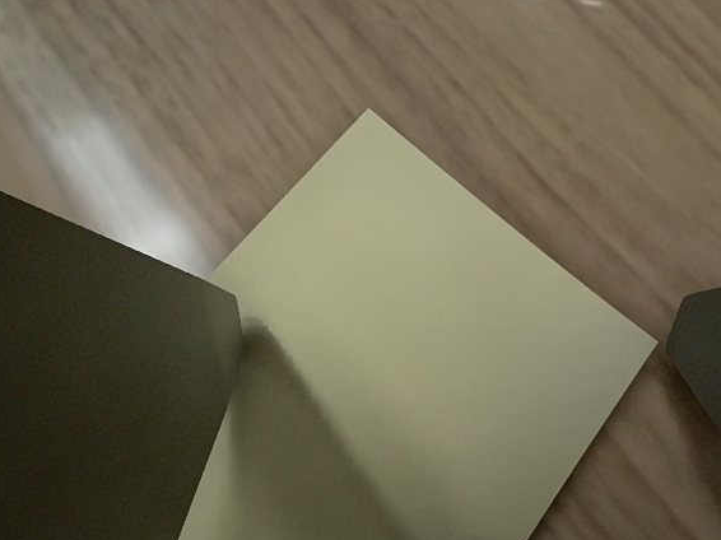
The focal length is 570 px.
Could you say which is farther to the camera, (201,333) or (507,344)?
(507,344)

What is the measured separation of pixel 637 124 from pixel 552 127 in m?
0.02

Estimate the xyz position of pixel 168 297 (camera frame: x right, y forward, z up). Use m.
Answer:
(-0.022, 0.065, -0.003)

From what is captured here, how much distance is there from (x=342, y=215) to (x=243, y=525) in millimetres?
57

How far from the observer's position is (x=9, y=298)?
39mm

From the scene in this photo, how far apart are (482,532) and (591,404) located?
29 millimetres

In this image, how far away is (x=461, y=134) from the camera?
0.393ft

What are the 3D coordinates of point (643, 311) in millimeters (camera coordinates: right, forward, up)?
(56, 111, -8)

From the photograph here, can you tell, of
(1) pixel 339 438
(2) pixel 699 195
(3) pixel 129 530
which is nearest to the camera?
(3) pixel 129 530

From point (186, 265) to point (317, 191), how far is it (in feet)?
0.10

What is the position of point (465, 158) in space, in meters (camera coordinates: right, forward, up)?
(0.022, 0.118, 0.023)

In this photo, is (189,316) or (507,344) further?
(507,344)

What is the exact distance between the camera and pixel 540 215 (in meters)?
0.12

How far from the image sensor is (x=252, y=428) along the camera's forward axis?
97 mm

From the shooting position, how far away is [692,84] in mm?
124

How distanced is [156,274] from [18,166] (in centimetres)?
7.4

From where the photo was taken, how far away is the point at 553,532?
100 mm

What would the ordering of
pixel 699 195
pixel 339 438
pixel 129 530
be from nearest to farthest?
pixel 129 530, pixel 339 438, pixel 699 195

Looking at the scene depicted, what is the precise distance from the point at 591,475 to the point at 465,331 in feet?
0.12

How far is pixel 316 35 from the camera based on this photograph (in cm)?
12.5

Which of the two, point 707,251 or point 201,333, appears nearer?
point 201,333

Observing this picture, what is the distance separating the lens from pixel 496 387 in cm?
9.9

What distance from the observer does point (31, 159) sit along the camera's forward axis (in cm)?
11.6
